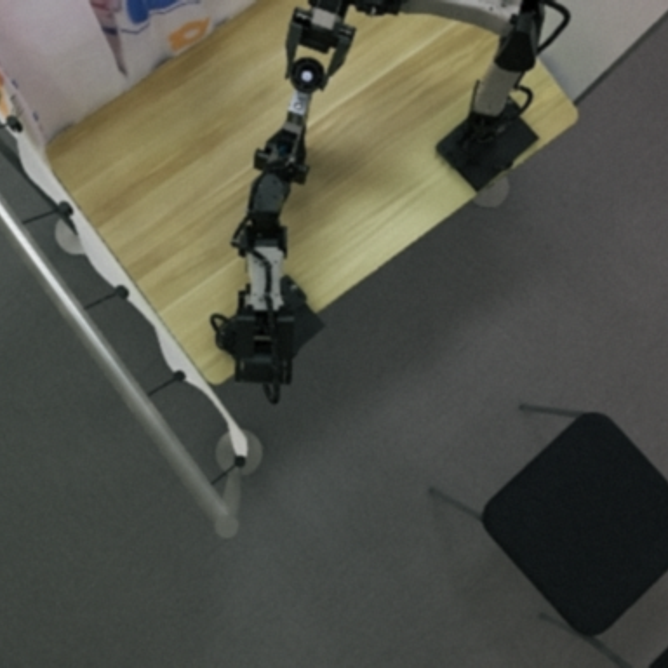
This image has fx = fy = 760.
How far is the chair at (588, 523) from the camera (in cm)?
187.1
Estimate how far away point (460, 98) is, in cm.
166.3
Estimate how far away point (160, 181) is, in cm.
161.8
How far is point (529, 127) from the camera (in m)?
1.645
